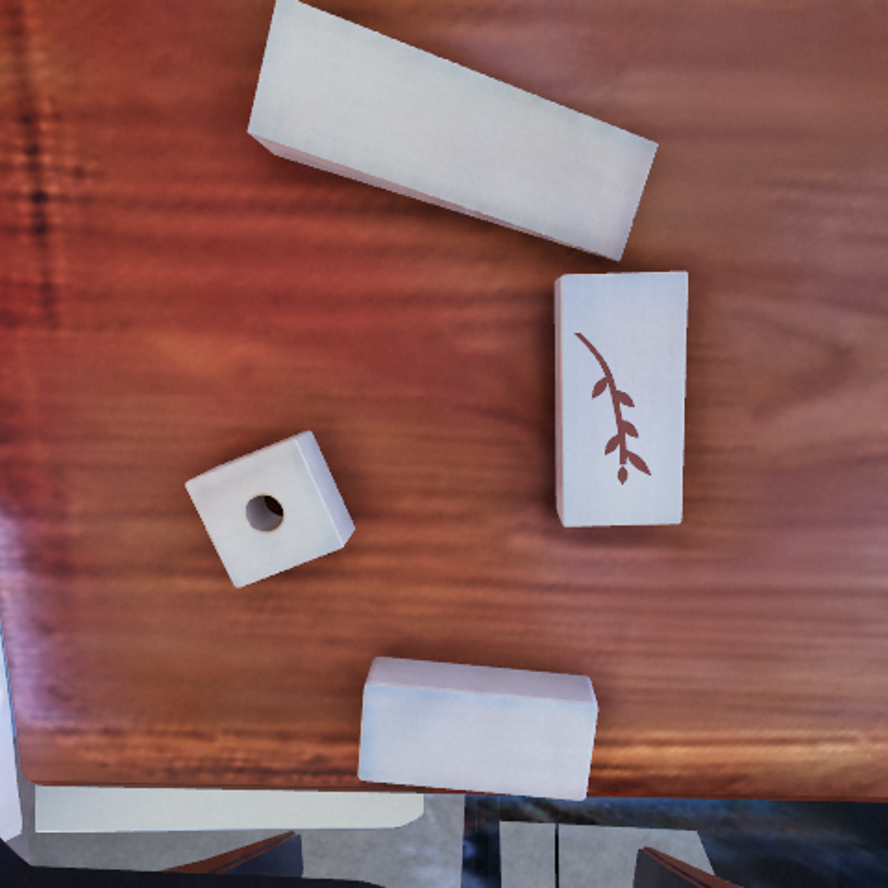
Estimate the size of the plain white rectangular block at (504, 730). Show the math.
Real span ~ 6.1 cm
Edge pixels: (362, 717), (593, 739)
Span in pixels = sqrt((593 - 362)**2 + (739 - 717)**2) = 232 px
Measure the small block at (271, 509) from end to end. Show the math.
Real span ~ 3.3 cm
Edge pixels: (211, 537), (334, 482)
Span in pixels = sqrt((334 - 211)**2 + (537 - 482)**2) = 135 px
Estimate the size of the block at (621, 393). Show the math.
Real span ~ 6.0 cm
Edge pixels: (621, 273), (621, 524)
Span in pixels = 524 - 273 = 251 px
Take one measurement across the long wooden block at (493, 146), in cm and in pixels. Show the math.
Real span ~ 9.1 cm
Edge pixels: (261, 69), (641, 196)
Span in pixels = sqrt((641 - 261)**2 + (196 - 69)**2) = 401 px
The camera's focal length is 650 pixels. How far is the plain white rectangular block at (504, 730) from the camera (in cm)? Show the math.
Depth = focal length * real span / span in pixels = 650 * 6.1 / 232 = 17.1 cm
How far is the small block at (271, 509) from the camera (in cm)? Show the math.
Depth = focal length * real span / span in pixels = 650 * 3.3 / 135 = 15.9 cm
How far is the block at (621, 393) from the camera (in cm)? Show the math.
Depth = focal length * real span / span in pixels = 650 * 6.0 / 251 = 15.5 cm
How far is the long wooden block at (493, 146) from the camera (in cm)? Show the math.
Depth = focal length * real span / span in pixels = 650 * 9.1 / 401 = 14.8 cm
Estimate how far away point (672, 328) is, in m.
0.152
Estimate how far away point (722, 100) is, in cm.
15.7
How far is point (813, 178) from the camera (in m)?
0.160
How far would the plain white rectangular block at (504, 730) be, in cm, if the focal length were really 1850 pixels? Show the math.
Depth = focal length * real span / span in pixels = 1850 * 6.1 / 232 = 48.6 cm
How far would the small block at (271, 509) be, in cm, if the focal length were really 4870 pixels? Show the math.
Depth = focal length * real span / span in pixels = 4870 * 3.3 / 135 = 119.0 cm
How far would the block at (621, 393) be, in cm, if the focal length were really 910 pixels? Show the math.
Depth = focal length * real span / span in pixels = 910 * 6.0 / 251 = 21.8 cm
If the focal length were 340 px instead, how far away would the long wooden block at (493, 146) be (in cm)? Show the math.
Depth = focal length * real span / span in pixels = 340 * 9.1 / 401 = 7.7 cm
